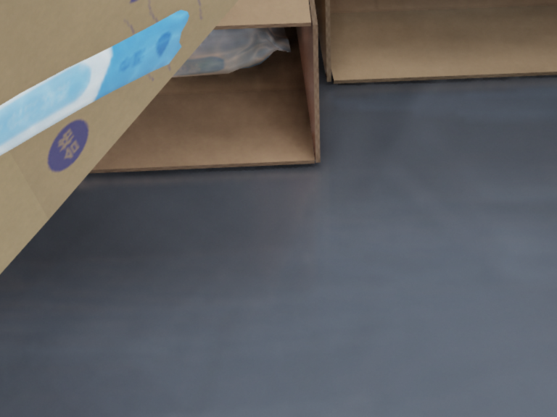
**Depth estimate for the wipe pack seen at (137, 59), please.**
approximately 23.4 inches

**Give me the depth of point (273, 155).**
approximately 30.8 inches

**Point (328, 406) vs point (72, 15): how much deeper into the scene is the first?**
approximately 6.1 inches

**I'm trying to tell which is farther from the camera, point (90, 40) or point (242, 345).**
point (242, 345)

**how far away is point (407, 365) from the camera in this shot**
approximately 28.5 inches

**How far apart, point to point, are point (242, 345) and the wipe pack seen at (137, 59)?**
approximately 6.6 inches

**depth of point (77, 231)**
approximately 29.8 inches

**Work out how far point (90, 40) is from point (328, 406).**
approximately 8.0 inches

